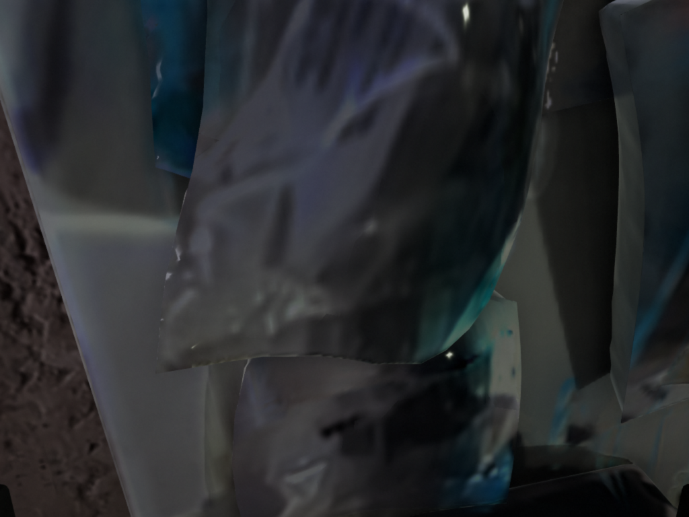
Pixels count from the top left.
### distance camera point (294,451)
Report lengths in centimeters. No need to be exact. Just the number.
27

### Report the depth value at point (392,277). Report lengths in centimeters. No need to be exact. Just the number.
20

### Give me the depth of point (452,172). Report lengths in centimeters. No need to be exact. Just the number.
18

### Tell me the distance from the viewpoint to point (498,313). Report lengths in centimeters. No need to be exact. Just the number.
25

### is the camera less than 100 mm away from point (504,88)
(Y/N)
N

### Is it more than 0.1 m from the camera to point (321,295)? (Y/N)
Y

